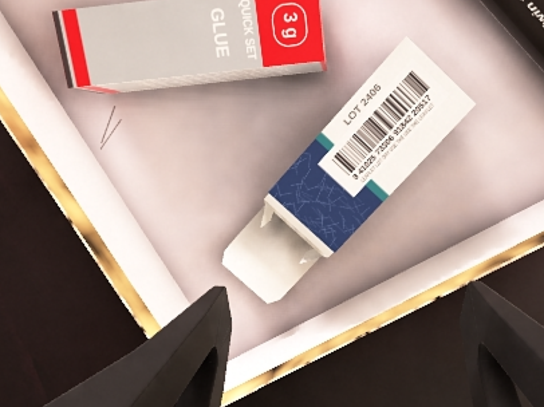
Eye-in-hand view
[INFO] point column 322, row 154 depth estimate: 16 cm
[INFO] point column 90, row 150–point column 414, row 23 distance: 15 cm
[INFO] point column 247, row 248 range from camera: 20 cm
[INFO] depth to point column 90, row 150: 21 cm
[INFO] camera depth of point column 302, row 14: 17 cm
